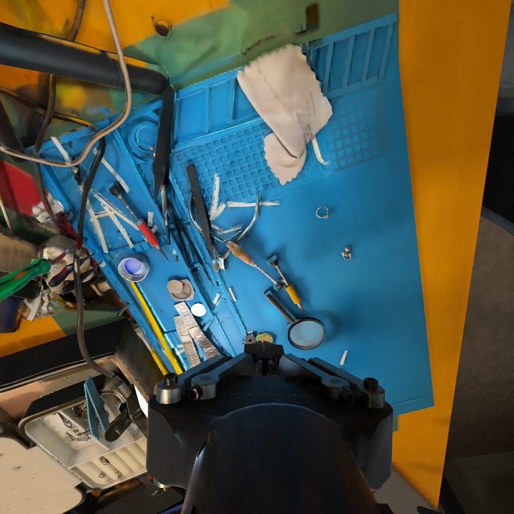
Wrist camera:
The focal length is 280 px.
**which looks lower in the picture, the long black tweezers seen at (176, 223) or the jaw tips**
the jaw tips

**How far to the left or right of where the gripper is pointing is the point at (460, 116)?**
right by 19.4 cm

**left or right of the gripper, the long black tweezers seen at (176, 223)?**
left

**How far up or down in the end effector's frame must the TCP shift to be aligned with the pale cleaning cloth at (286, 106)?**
up by 20.3 cm

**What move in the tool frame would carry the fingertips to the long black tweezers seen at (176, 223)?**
left by 8.7 cm / up by 10.4 cm / forward by 7.6 cm

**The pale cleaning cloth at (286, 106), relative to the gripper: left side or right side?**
right

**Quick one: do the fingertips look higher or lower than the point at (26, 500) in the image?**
higher

